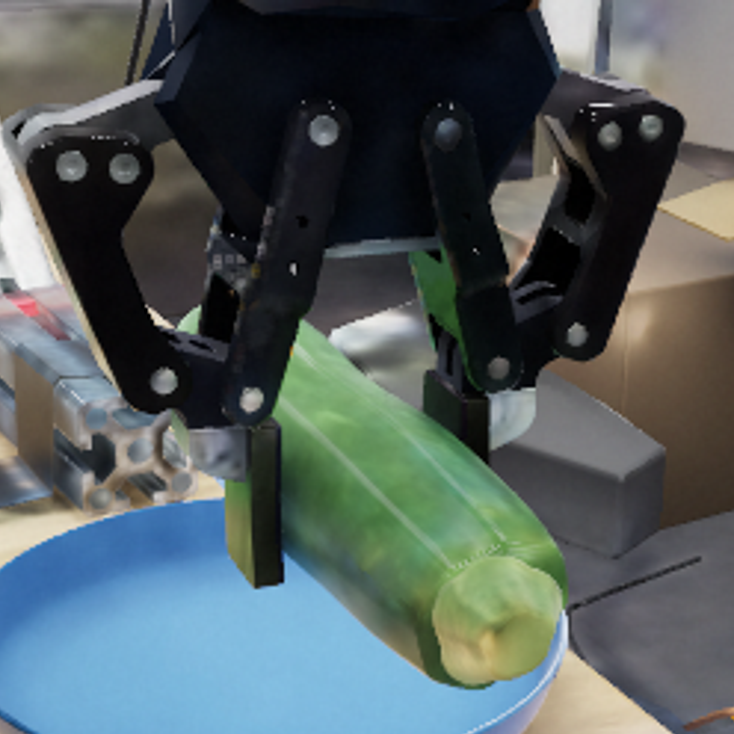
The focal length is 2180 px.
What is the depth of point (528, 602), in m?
0.393
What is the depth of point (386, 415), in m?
0.462
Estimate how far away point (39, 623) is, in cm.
69.7
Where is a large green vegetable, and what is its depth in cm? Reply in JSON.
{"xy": [457, 537], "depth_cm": 41.4}
